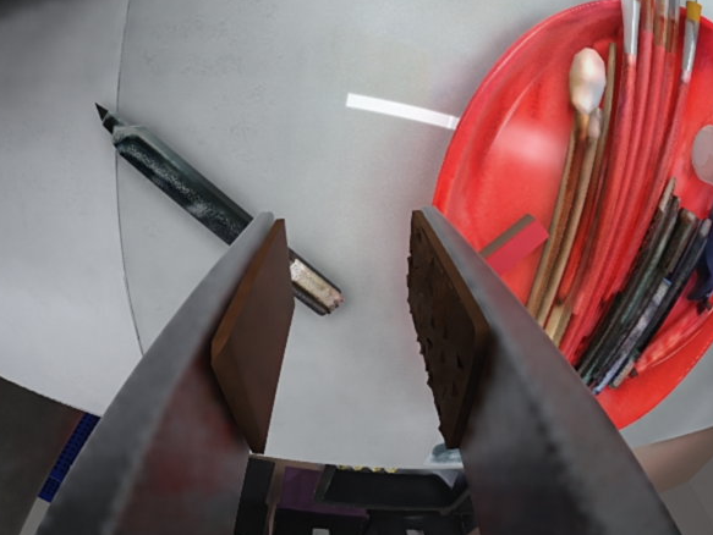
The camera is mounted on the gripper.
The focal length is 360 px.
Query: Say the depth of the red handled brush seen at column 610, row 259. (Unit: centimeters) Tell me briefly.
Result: 14.5 cm from the camera.
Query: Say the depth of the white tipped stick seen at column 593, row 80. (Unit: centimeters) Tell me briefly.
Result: 10.3 cm from the camera.
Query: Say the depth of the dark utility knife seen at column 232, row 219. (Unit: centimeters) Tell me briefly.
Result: 13.7 cm from the camera.
